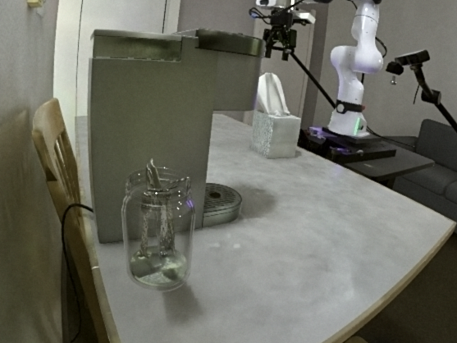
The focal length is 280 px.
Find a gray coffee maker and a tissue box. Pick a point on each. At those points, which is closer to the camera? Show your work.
Gray coffee maker: at (155, 98), depth ≈ 34.3 cm
Tissue box: at (268, 132), depth ≈ 82.3 cm
Depths: 34.3 < 82.3
Answer: gray coffee maker
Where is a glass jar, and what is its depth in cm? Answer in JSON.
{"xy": [148, 230], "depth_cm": 26.8}
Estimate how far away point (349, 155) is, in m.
0.987
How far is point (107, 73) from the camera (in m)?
0.304
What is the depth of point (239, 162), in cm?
77.7
